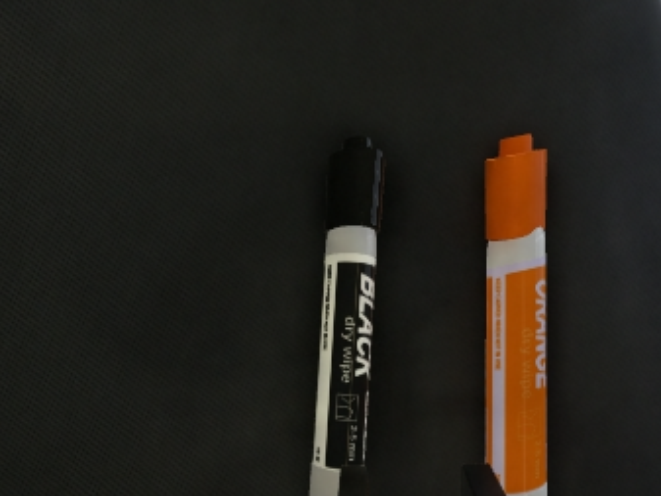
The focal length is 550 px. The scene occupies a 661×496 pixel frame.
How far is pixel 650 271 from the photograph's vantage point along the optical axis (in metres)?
0.180

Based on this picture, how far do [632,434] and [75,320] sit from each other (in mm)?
193

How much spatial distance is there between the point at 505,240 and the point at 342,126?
0.209ft

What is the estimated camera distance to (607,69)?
0.178 meters

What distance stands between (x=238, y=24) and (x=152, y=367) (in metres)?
0.116

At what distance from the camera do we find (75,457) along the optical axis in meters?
0.191

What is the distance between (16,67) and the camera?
18.3 centimetres

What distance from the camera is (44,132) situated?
0.605 ft

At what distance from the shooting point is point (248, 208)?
184 mm

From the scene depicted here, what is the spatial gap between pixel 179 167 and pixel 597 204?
0.455 ft

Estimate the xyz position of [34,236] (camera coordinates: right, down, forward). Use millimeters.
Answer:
(-95, -3, 187)

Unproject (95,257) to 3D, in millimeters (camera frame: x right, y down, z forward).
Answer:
(-76, 4, 187)

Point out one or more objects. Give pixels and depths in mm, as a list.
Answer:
- black marker (355, 314): 168 mm
- orange marker (508, 332): 169 mm

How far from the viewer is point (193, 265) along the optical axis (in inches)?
7.35

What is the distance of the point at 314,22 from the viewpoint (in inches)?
7.01
